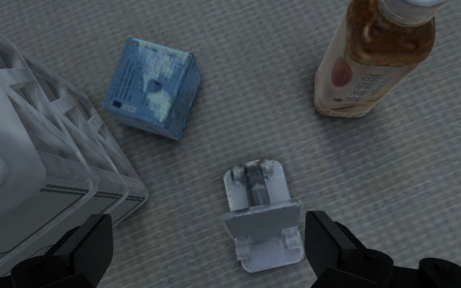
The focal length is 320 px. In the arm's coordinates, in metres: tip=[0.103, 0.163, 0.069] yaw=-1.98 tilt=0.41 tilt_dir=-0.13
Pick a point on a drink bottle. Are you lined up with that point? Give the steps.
Drink bottle: at (378, 57)
Spot straight below the gripper: (227, 221)
Gap right in the image ~ 0.111 m
Gap up in the image ~ 0.113 m
Image right, in the arm's axes = (cos(yaw), sin(yaw)) = (cos(-1.98), sin(-1.98)) = (-0.398, -0.917)
Image up, in the arm's axes = (-sin(yaw), cos(yaw)) = (0.917, -0.398)
Move = gap right * image right + gap up * image up = 0.111 * (-0.398, -0.917) + 0.113 * (0.917, -0.398) = (0.059, -0.147) m
Goal = tip + move = (0.103, 0.163) + (0.059, -0.147) = (0.162, 0.016) m
Length of the move = sqrt(0.059**2 + (-0.147)**2) = 0.158 m
Lined up (within 0.02 m)? 0.158 >= 0.02, so no
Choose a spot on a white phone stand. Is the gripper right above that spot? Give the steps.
White phone stand: at (263, 226)
Spot straight below the gripper: (227, 221)
Gap right in the image ~ 0.029 m
Gap up in the image ~ -0.006 m
Image right, in the arm's axes = (cos(yaw), sin(yaw)) = (cos(-1.98), sin(-1.98)) = (-0.398, -0.917)
Image up, in the arm's axes = (-sin(yaw), cos(yaw)) = (0.917, -0.398)
Move = gap right * image right + gap up * image up = 0.029 * (-0.398, -0.917) + (-0.006) * (0.917, -0.398) = (-0.017, -0.024) m
Goal = tip + move = (0.103, 0.163) + (-0.017, -0.024) = (0.086, 0.139) m
Length of the move = sqrt((-0.017)**2 + (-0.024)**2) = 0.029 m
Lined up (within 0.02 m)? 0.029 >= 0.02, so no
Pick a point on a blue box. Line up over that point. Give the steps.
Blue box: at (161, 75)
Spot straight below the gripper: (227, 221)
Gap right in the image ~ -0.068 m
Gap up in the image ~ 0.143 m
Image right, in the arm's axes = (cos(yaw), sin(yaw)) = (cos(-1.98), sin(-1.98)) = (-0.398, -0.917)
Image up, in the arm's axes = (-sin(yaw), cos(yaw)) = (0.917, -0.398)
Move = gap right * image right + gap up * image up = -0.068 * (-0.398, -0.917) + 0.143 * (0.917, -0.398) = (0.158, 0.005) m
Goal = tip + move = (0.103, 0.163) + (0.158, 0.005) = (0.261, 0.168) m
Length of the move = sqrt(0.158**2 + 0.005**2) = 0.158 m
Already lined up (within 0.02 m)? 0.158 >= 0.02, so no
